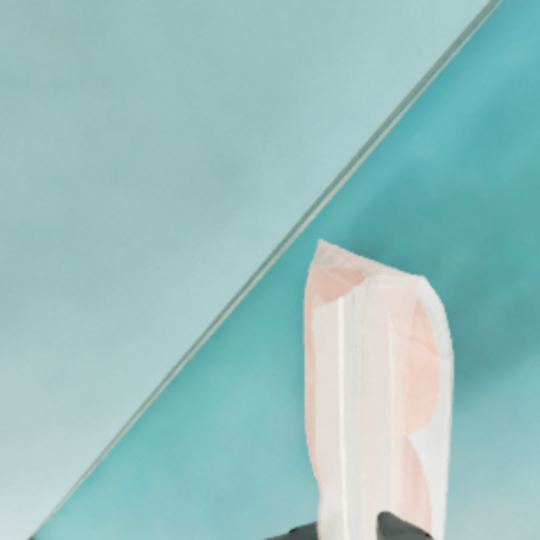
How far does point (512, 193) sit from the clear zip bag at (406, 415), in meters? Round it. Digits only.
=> 0.13
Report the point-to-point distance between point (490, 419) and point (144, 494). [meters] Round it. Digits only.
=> 0.31
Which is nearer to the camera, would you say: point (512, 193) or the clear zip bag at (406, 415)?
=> clear zip bag at (406, 415)
